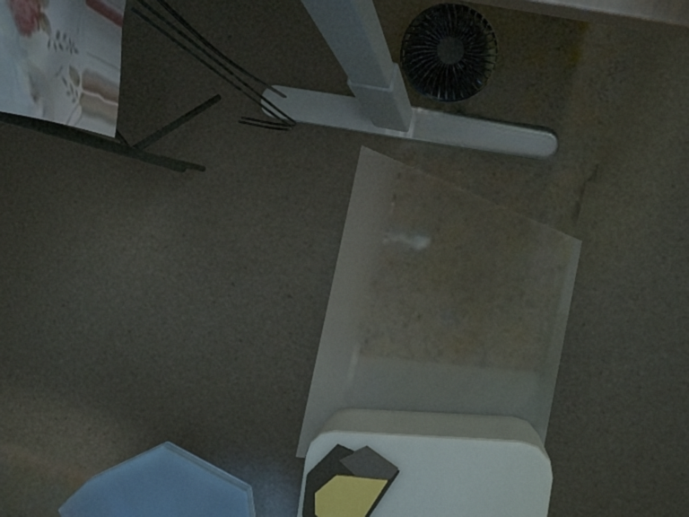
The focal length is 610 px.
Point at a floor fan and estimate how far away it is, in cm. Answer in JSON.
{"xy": [465, 55], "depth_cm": 128.3}
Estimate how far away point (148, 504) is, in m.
1.06
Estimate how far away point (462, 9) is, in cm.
128.5
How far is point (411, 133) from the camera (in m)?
1.36
